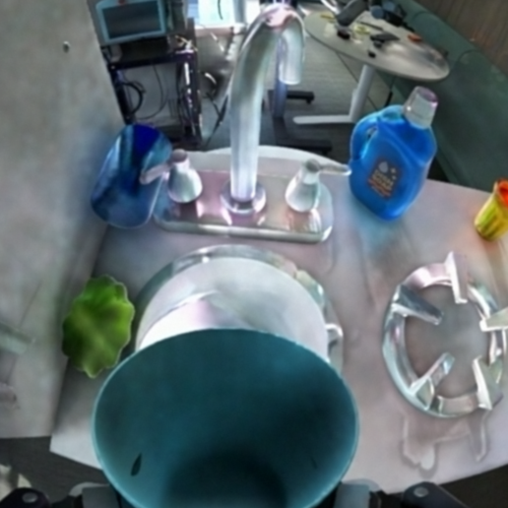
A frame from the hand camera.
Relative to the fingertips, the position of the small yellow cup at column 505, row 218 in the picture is higher.
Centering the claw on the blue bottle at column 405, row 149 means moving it 13.5 cm to the right and 17.2 cm up.
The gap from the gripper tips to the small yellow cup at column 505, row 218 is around 31.3 cm.
